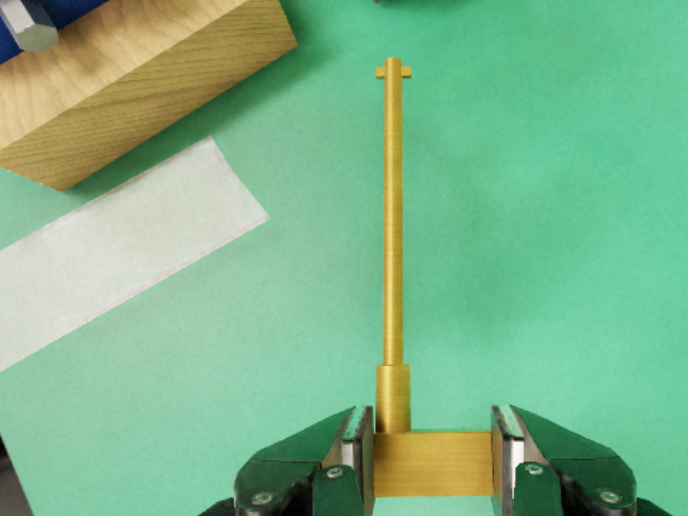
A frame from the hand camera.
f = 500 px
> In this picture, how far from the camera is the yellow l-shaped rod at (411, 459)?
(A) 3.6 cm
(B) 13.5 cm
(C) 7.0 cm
B
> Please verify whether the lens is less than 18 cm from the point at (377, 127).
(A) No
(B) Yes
A
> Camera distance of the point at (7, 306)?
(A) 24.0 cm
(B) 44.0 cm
A
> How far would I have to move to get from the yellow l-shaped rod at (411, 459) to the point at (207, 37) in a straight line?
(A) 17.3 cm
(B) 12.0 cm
A
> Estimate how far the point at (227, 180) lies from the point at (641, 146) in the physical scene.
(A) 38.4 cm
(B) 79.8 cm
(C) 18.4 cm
C
